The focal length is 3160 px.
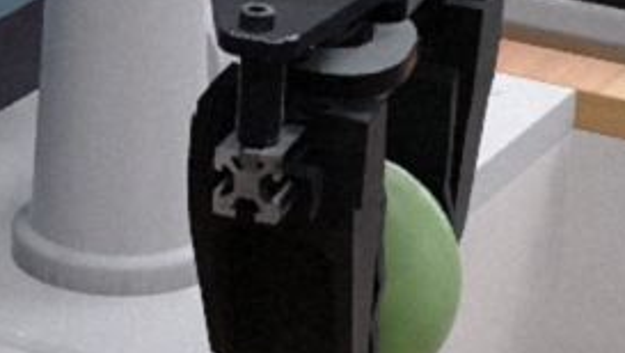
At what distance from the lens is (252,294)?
47.7cm

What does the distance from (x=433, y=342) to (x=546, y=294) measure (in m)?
0.37

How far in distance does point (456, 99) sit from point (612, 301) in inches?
14.28

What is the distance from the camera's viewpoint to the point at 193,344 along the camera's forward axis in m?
0.69

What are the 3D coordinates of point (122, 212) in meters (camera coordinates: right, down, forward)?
(-0.042, 0.008, 0.707)

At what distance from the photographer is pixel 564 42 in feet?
2.86

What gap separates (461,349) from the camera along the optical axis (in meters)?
0.81

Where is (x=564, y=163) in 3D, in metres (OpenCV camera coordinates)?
(0.068, -0.003, 0.852)

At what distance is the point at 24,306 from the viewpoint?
0.70 meters

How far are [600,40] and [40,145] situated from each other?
0.685 feet

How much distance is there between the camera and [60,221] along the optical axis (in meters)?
0.71

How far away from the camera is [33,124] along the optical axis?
80.3cm

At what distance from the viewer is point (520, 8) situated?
0.88m

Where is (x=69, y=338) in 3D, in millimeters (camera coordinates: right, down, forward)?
(-53, 35, 688)

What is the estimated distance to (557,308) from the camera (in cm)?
87.2
